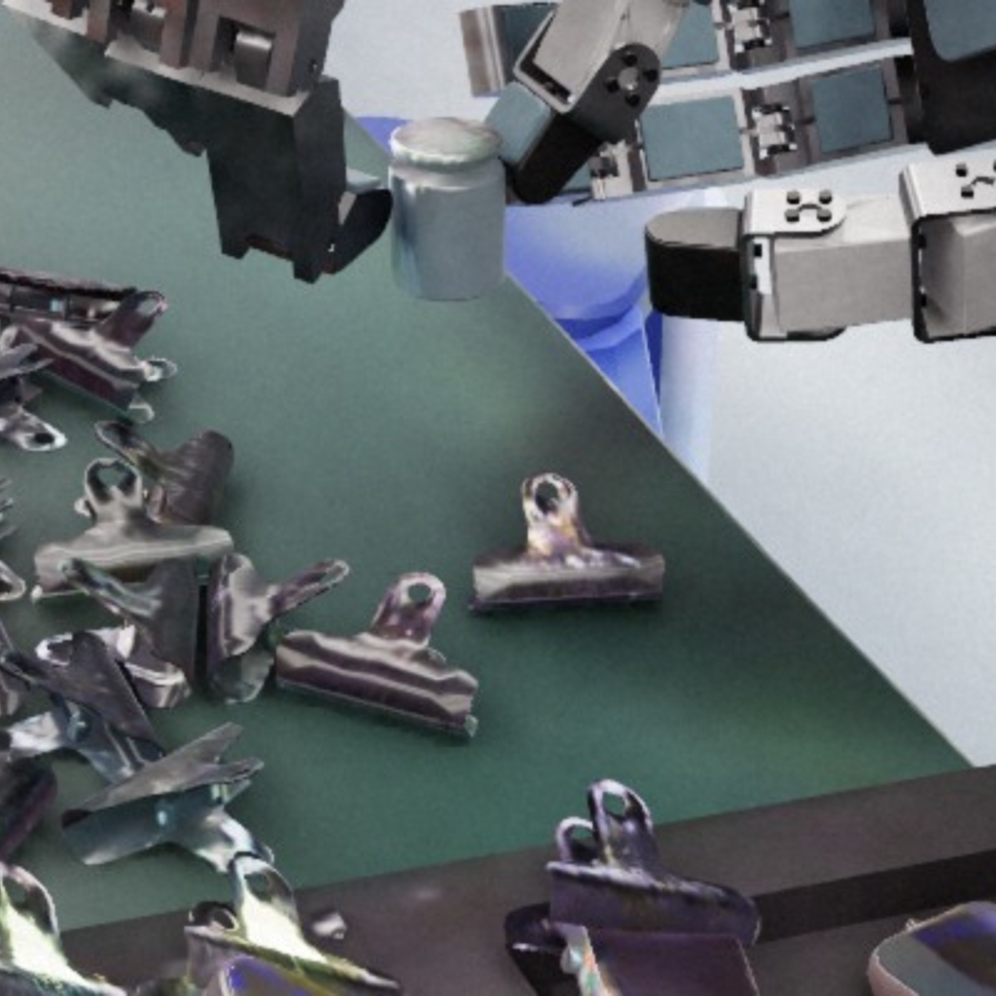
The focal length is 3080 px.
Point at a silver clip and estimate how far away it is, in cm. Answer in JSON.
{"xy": [202, 780], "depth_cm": 72.4}
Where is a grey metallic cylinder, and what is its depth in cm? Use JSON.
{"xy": [444, 200], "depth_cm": 79.4}
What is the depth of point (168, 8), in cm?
73.1
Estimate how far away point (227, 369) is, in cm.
96.8
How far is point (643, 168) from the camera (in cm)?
89.9
